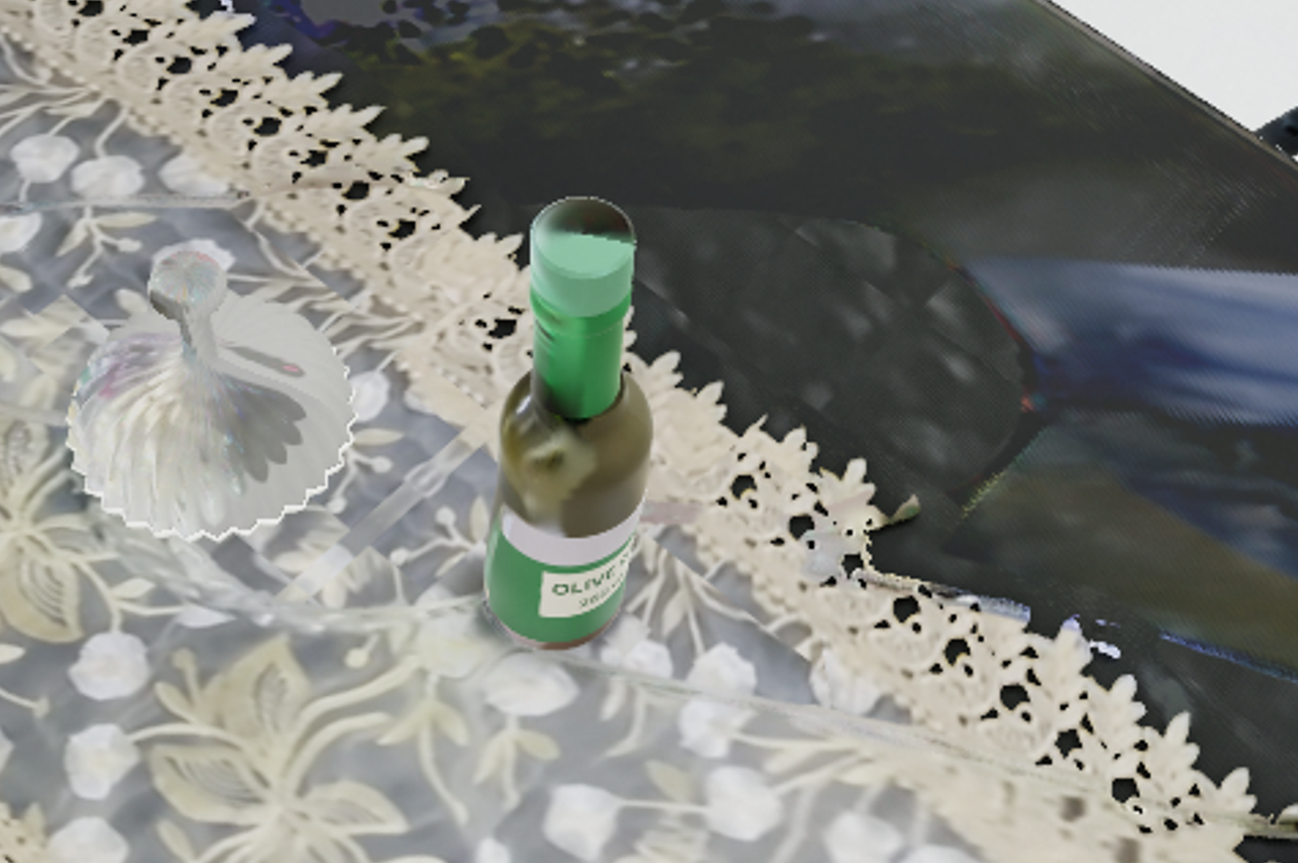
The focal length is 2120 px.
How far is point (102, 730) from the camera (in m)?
0.758
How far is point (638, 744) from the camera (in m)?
0.780
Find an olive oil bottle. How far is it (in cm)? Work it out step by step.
Location: (561, 487)
Opposite edges: (497, 461), (647, 476)
Apparent span = sqrt((647 - 497)**2 + (476 - 461)**2) = 151 px
Actual span ~ 5.1 cm
Depth = focal length * actual span / apparent span = 2120 * 5.1 / 151 = 71.6 cm
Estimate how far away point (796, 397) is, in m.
0.887
